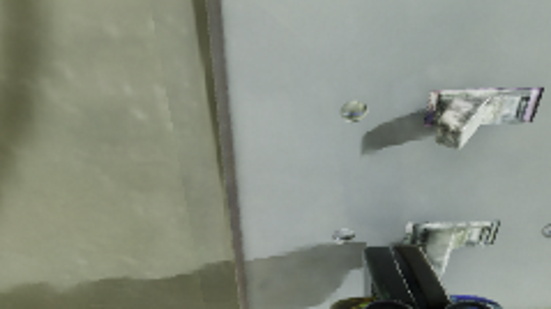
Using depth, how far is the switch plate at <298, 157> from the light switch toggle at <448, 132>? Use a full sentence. A straight line from the switch plate at <298, 157> to the light switch toggle at <448, 132> would be 3.8 cm long.
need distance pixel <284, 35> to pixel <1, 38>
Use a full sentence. The distance separating pixel <284, 35> and pixel <1, 38> is roughly 6.1 cm.
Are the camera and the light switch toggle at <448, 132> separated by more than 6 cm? Yes
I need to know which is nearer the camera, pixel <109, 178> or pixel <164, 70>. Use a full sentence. Measured from the camera, the closer of pixel <109, 178> and pixel <164, 70> is pixel <164, 70>.
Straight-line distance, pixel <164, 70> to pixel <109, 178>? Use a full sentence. The distance of pixel <164, 70> from pixel <109, 178> is about 3.8 cm.
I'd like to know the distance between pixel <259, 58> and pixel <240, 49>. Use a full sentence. The actual distance between pixel <259, 58> and pixel <240, 49> is close to 0.5 cm.
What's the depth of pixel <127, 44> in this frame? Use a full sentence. The camera is separated from pixel <127, 44> by 13.2 cm.
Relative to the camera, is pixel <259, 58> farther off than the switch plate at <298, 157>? No
